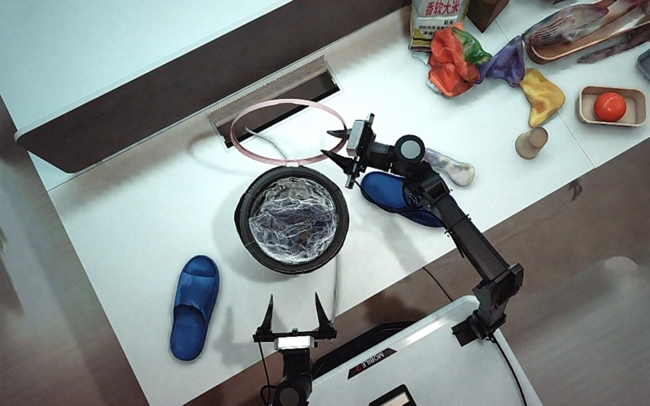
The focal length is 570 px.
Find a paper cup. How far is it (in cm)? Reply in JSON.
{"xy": [532, 142], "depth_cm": 155.3}
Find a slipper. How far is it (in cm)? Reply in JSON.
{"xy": [204, 275], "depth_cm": 152.8}
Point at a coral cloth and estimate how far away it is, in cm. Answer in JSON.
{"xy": [452, 66], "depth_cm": 160.0}
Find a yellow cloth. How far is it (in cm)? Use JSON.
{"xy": [539, 92], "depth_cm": 163.2}
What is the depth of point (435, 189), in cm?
116.2
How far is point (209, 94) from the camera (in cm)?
156.5
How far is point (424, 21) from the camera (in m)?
1.557
